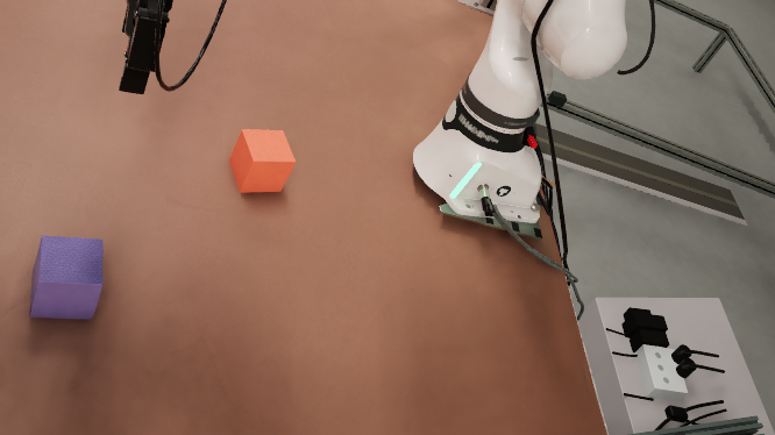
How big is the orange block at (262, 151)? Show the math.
Real size ≈ 8.3 cm
Endpoints: (262, 130), (262, 191)
Size in the image = 191 - 130 = 61 px
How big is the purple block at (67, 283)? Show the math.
Real size ≈ 8.3 cm
Endpoints: (65, 318), (70, 237)
Size in the image = √((70 - 65)² + (318 - 237)²) = 81 px
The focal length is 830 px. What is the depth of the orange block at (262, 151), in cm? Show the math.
Distance = focal length × real size / size in the image = 830 × 8.3 / 61 = 112.9 cm
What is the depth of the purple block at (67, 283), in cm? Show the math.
Distance = focal length × real size / size in the image = 830 × 8.3 / 81 = 85.0 cm
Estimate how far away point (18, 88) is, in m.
1.075
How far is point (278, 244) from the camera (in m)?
1.074
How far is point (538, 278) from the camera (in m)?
1.253
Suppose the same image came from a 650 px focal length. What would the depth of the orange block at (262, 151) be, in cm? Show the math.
Distance = focal length × real size / size in the image = 650 × 8.3 / 61 = 88.4 cm
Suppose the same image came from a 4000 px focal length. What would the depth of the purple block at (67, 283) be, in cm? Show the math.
Distance = focal length × real size / size in the image = 4000 × 8.3 / 81 = 409.9 cm
